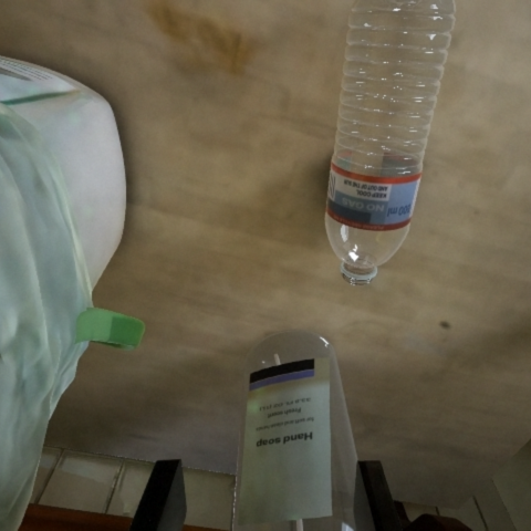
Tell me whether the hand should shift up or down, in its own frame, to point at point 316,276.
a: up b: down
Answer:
b: down
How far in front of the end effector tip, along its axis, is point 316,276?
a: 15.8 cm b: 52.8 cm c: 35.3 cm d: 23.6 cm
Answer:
d: 23.6 cm
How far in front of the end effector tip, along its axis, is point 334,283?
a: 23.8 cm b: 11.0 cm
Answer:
a: 23.8 cm
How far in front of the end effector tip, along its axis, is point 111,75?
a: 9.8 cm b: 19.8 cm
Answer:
b: 19.8 cm
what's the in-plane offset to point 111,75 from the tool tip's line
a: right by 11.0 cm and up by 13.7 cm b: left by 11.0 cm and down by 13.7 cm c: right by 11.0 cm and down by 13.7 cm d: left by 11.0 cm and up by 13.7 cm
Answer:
d: left by 11.0 cm and up by 13.7 cm
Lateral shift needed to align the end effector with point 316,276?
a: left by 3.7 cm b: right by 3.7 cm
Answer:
b: right by 3.7 cm
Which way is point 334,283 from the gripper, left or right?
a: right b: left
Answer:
a: right
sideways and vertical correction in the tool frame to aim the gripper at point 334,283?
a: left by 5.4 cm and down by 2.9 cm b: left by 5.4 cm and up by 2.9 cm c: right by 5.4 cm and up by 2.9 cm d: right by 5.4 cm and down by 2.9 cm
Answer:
d: right by 5.4 cm and down by 2.9 cm
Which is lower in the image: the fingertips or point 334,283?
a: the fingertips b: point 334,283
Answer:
a: the fingertips
